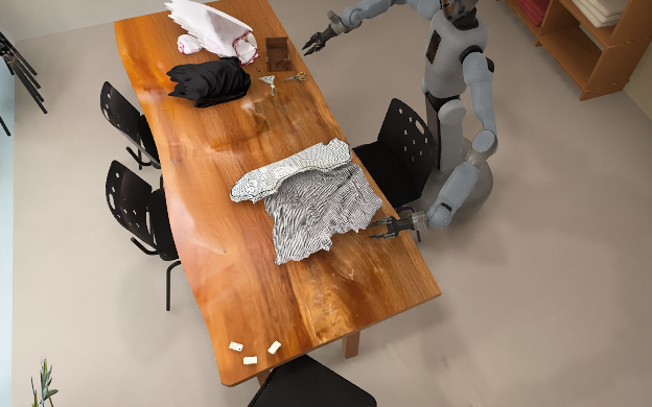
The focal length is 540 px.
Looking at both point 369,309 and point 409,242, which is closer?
point 369,309

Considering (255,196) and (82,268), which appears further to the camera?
(82,268)

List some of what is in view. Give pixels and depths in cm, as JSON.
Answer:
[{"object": "white cloth", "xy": [217, 23], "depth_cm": 297.0}, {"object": "black garment", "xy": [223, 88], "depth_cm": 278.2}, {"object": "chair", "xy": [383, 156], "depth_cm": 302.7}, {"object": "wooden box", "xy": [276, 62], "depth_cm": 293.7}]

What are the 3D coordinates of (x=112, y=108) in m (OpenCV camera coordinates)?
(-1.167, -0.522, 2.960)

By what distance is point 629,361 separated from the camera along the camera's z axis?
9.236 ft

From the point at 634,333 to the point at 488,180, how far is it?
1.119 meters

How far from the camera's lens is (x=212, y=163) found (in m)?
2.619

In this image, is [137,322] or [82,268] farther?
[82,268]

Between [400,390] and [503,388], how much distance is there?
516mm

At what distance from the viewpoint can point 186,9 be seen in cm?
299.7

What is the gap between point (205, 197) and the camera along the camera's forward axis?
2.503 m

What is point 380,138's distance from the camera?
307.7 cm

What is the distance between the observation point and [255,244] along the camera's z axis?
235.7cm

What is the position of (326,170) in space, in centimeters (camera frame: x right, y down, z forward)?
(0.2, -15.3, 251.9)

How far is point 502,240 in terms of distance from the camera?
324.1 centimetres

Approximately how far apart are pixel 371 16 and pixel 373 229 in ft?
3.523

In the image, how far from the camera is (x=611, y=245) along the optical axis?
3212 mm

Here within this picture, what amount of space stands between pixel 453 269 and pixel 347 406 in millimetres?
1170
